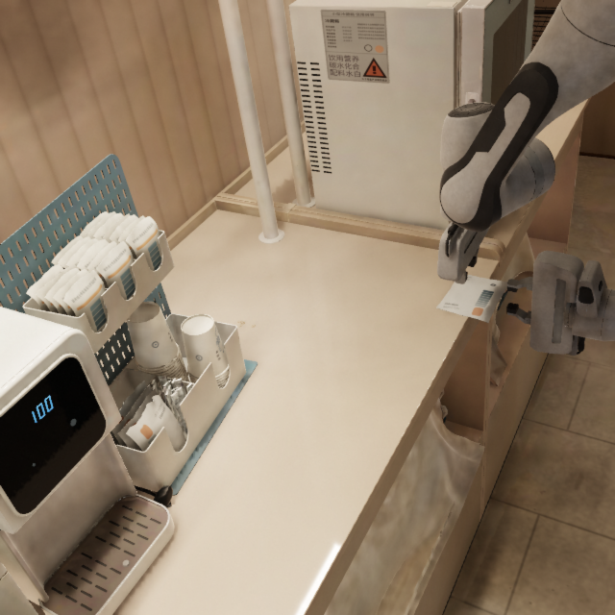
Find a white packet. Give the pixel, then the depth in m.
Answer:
[461,302], 1.279 m

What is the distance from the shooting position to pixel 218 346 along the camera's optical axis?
1122mm

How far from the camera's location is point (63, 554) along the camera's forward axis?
0.93 metres

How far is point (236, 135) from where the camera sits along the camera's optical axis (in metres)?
1.70

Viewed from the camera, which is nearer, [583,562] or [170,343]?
[170,343]

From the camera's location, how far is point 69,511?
3.032ft

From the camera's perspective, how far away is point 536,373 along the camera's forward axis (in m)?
2.26

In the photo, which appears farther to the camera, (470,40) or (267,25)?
(267,25)

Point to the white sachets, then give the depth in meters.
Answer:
[149,231], 0.981 meters

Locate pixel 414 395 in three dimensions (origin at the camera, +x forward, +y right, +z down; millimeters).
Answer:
(1121, 170, 140)

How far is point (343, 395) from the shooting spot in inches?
44.93

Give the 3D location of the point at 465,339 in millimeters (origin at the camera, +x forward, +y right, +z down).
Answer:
(1346, 302, 61)

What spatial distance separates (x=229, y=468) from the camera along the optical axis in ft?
3.45

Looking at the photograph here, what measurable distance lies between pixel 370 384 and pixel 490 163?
1.366 feet

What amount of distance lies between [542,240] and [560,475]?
0.74 meters

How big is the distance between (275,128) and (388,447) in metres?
1.06

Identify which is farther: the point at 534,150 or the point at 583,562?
the point at 583,562

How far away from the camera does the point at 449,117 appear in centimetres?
104.0

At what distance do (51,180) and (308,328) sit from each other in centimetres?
52.5
